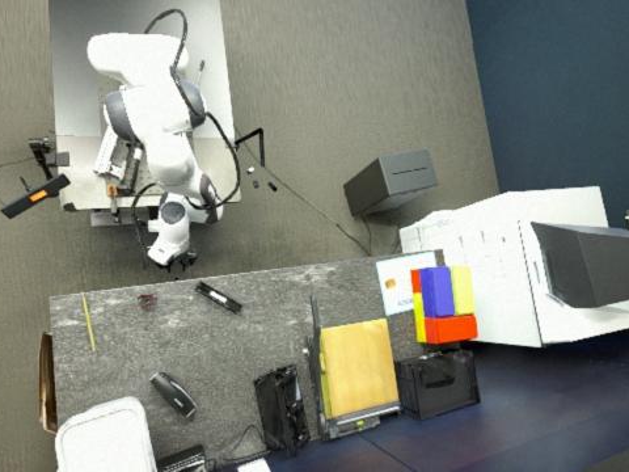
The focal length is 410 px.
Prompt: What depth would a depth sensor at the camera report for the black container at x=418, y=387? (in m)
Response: 1.54 m

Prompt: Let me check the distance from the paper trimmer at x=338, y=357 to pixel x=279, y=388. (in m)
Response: 0.25 m

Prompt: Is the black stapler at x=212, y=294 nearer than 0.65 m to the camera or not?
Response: no

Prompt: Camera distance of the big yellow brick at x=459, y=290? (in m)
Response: 1.59 m

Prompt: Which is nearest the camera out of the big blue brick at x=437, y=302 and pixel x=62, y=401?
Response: pixel x=62, y=401

